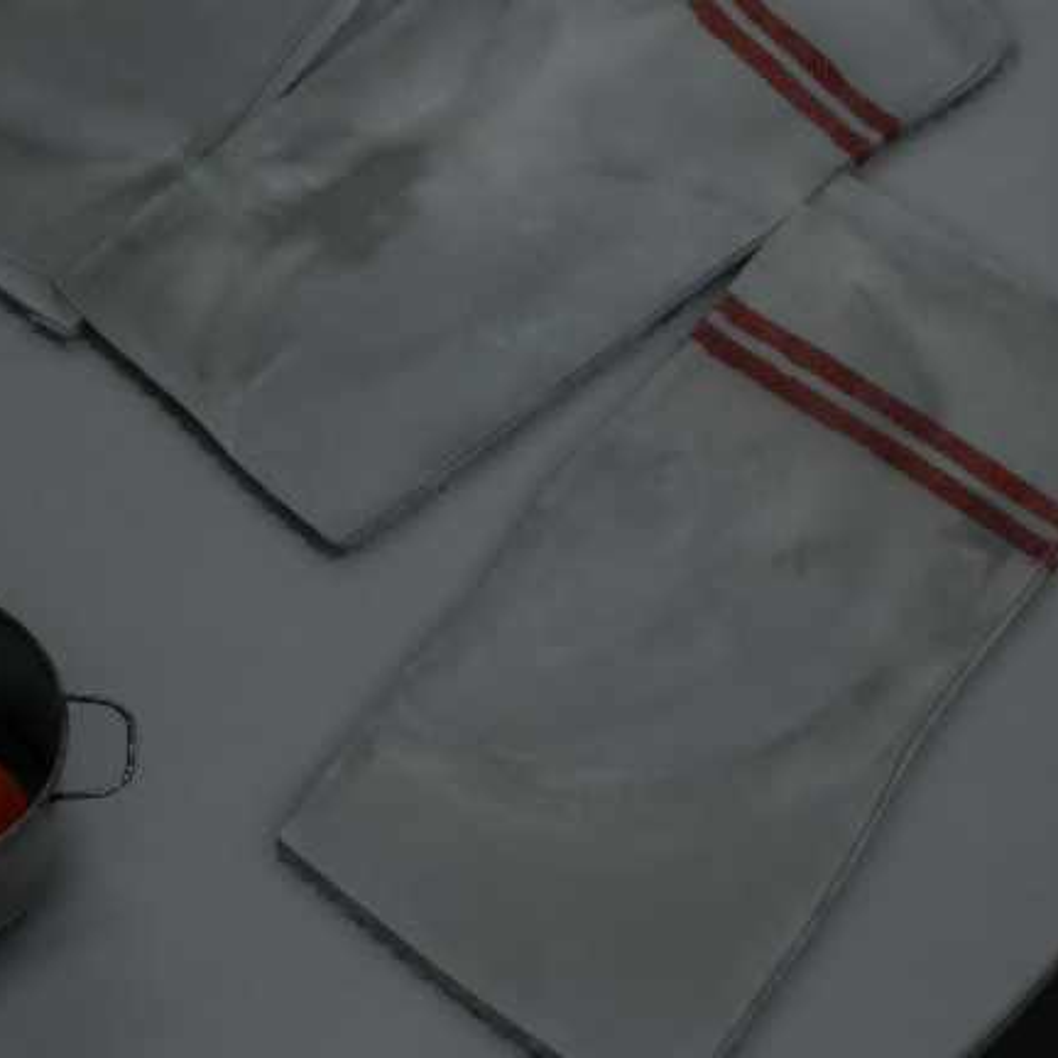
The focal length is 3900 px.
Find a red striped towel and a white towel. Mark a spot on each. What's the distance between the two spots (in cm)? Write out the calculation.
Red striped towel: at (726, 686), depth ≈ 123.1 cm
White towel: at (287, 307), depth ≈ 128.5 cm
Difference in the image plane ≈ 18.7 cm
Depth difference = 128.5 - 123.1 = 5.4 cm
Total distance = √(difference in the image plane² + depth difference²) = √(18.7² + 5.4²) = 19.5 cm
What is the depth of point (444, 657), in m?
1.224
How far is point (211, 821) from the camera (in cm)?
119.4
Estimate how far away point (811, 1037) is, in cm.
117.8
